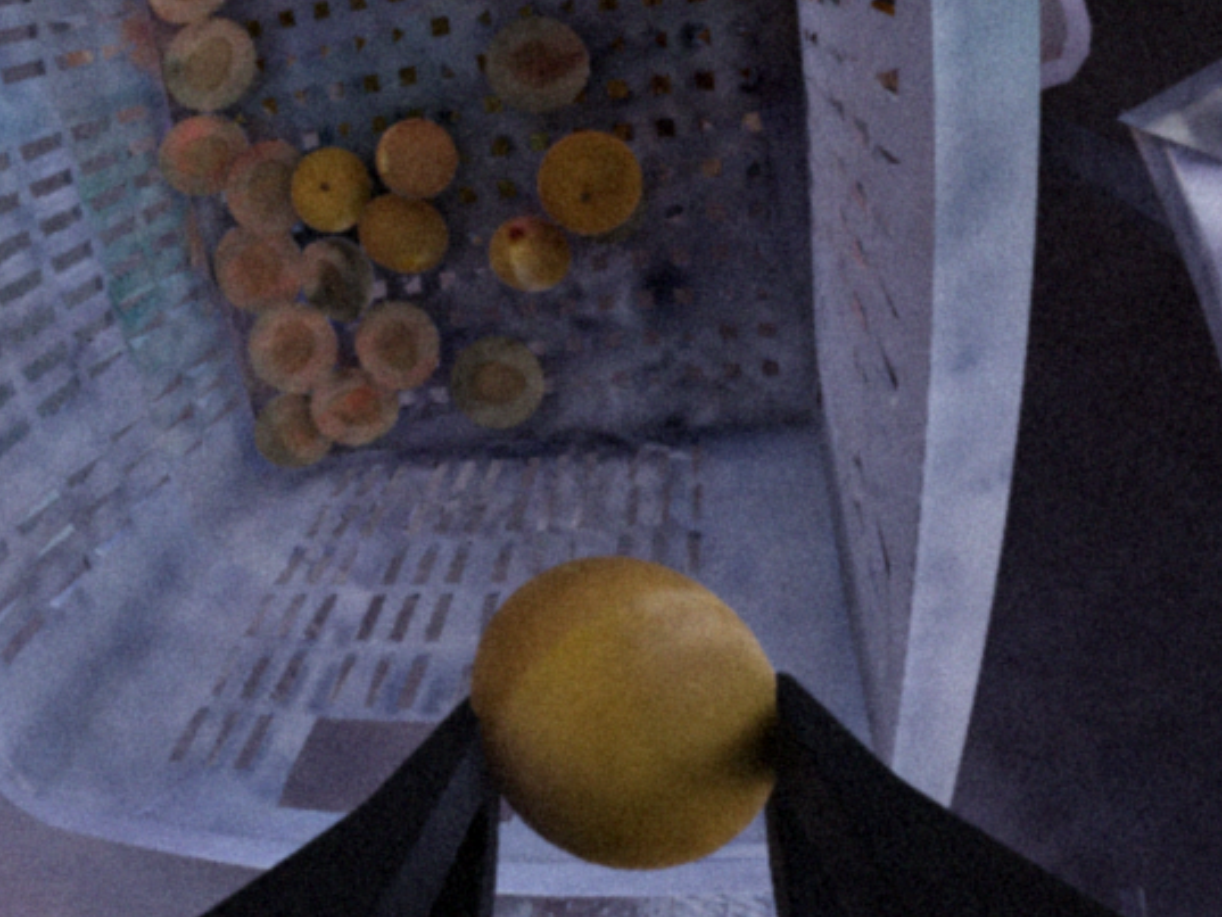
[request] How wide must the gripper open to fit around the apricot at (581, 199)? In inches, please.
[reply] 1.8
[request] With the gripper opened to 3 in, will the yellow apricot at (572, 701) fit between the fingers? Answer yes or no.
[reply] Yes
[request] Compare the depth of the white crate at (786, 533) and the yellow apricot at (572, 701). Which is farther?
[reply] white crate
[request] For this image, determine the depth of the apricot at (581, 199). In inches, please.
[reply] 14.0
